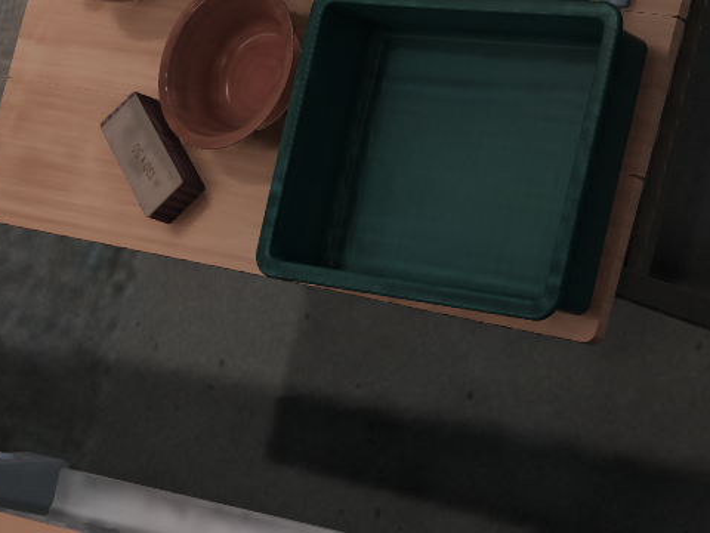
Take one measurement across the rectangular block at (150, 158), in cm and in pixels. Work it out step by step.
Actual size ≈ 6.3 cm
Endpoints: (123, 173), (181, 142)
Size in pixels = √((181 - 123)² + (173 - 142)²) = 66 px
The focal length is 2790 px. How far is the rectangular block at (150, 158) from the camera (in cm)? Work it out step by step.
Depth = focal length × actual size / size in pixels = 2790 × 6.3 / 66 = 266.3 cm
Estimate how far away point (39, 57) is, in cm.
283.5
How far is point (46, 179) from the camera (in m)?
2.79
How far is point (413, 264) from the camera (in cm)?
246.4
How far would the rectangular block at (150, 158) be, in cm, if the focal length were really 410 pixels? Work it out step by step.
Depth = focal length × actual size / size in pixels = 410 × 6.3 / 66 = 39.1 cm
